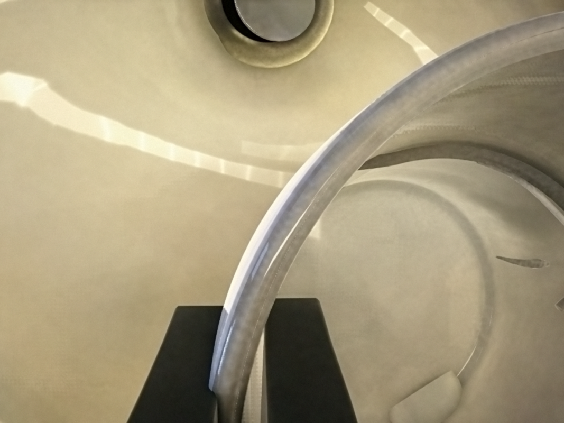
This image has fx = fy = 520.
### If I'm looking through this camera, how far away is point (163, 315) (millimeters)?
about 233 millimeters

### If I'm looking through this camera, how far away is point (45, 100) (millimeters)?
about 219 millimeters

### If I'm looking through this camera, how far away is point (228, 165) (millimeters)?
about 234 millimeters

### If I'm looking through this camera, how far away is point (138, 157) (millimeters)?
about 228 millimeters

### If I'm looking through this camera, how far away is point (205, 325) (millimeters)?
about 62 millimeters

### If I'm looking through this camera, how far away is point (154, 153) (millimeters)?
about 229 millimeters

